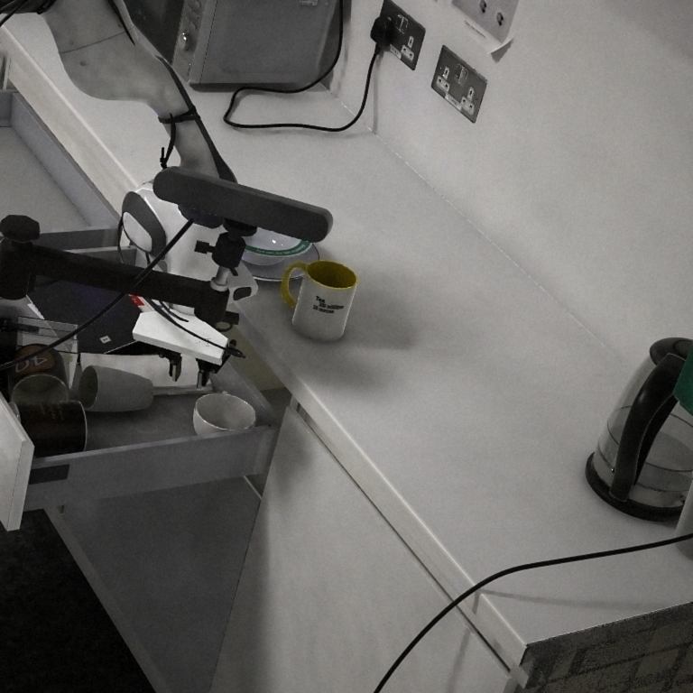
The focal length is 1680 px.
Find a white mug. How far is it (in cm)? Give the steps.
Position in the image: (334, 292)
Edges: (304, 335), (325, 260)
Apparent size = sqrt((325 - 304)^2 + (335 - 260)^2) = 78 px
Actual size ≈ 12.1 cm
Depth = focal length * actual size / apparent size = 1680 * 12.1 / 78 = 260.6 cm
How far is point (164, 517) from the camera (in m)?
2.889
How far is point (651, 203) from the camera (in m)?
2.635
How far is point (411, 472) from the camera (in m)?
2.330
